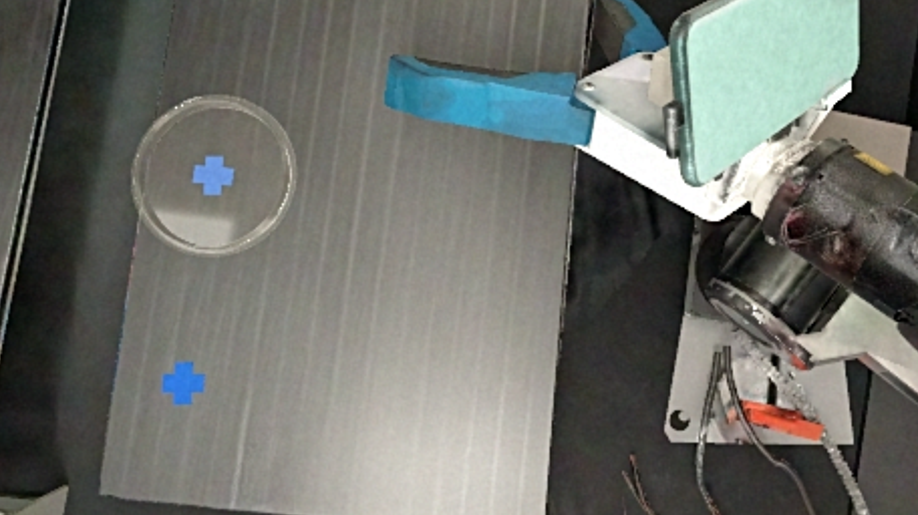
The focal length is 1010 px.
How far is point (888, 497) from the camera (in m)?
0.728
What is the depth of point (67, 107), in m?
0.751
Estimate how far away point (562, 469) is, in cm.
71.9
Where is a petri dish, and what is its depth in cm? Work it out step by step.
Position in the image: (192, 194)
Edges: (130, 176), (295, 176)
Apparent size = 295 - 130 = 165 px
True size ≈ 9.1 cm
Distance from the camera = focal length · true size / apparent size = 1010 · 9.1 / 165 = 55.7 cm
